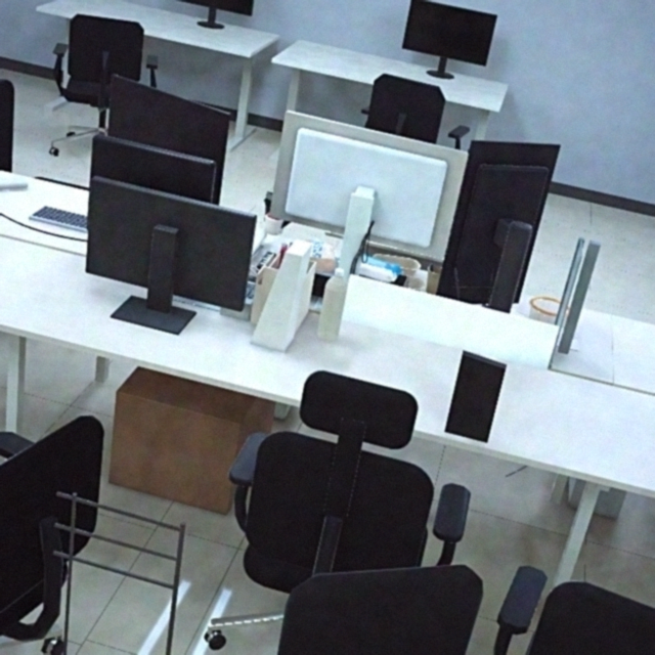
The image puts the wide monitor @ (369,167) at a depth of 3.69 m.
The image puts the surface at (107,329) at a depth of 3.44 m.
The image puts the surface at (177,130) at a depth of 3.78 m.
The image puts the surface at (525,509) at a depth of 4.25 m.
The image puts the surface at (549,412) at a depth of 3.42 m.
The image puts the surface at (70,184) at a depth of 5.25 m.
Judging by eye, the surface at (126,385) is 3.82 m from the camera.
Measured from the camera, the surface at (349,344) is 3.62 m away.
